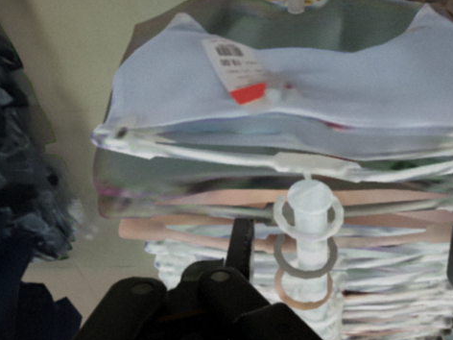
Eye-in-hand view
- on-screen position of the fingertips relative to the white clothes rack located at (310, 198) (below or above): Below.
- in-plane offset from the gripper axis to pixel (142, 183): 13 centimetres left and 4 centimetres down.
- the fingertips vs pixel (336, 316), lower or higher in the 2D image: Higher.
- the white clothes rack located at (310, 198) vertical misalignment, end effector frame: 2 centimetres down.
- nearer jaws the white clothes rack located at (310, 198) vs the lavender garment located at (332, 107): The white clothes rack.
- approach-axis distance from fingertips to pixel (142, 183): 17 centimetres.
